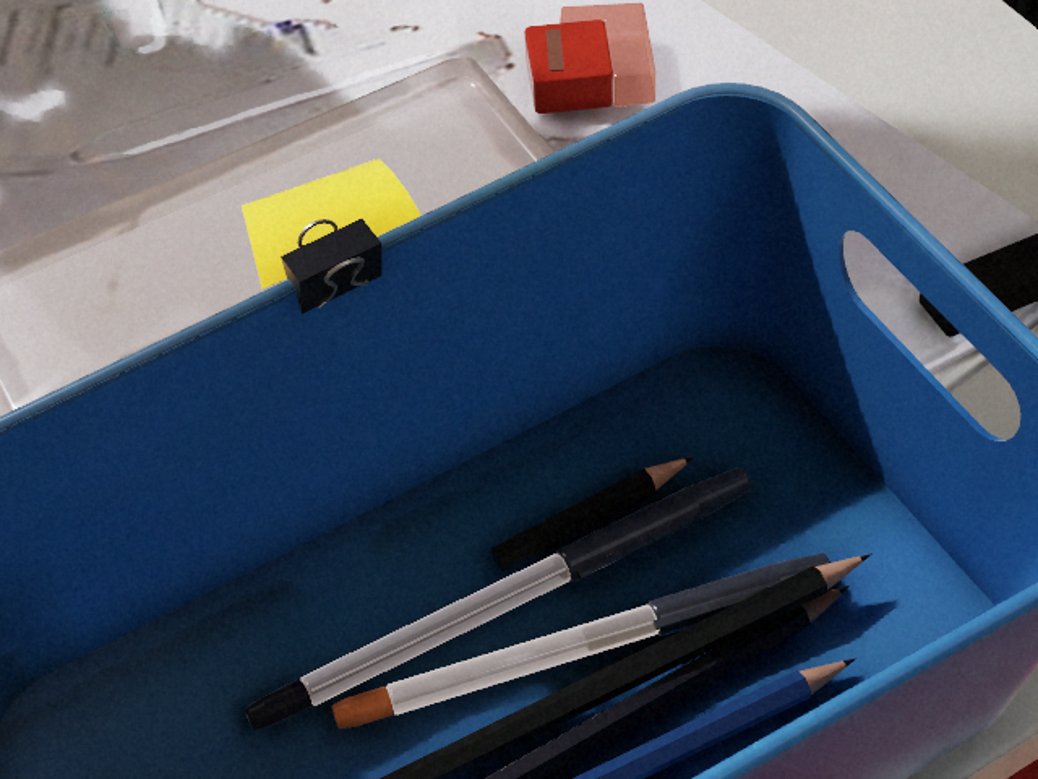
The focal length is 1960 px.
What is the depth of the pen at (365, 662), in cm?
51.8
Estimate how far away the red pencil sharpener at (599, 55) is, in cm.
63.3
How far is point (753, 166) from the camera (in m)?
0.523
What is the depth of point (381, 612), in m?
0.525
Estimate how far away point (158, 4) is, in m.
0.697
